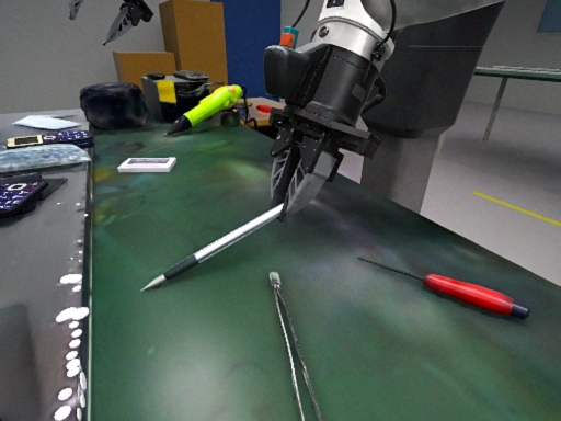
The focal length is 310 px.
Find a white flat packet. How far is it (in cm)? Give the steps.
Location: (47, 123)
Endpoints: (14, 123), (77, 123)
Span in pixels = 77 - 14 = 63 px
Physical span ≈ 14.3 cm
Distance from the camera = focal length × physical span / span in pixels = 310 × 14.3 / 63 = 70.4 cm
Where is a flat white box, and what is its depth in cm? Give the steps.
Location: (144, 162)
Endpoints: (120, 165), (174, 165)
Span in pixels = 174 - 120 = 54 px
Physical span ≈ 8.9 cm
Distance from the camera = focal length × physical span / span in pixels = 310 × 8.9 / 54 = 51.1 cm
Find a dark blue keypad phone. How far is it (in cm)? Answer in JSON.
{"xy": [11, 201], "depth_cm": 33.5}
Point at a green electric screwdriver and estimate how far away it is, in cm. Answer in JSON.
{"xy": [202, 111], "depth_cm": 75.2}
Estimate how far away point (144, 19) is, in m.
0.600
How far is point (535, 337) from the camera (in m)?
0.238
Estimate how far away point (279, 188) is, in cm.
33.4
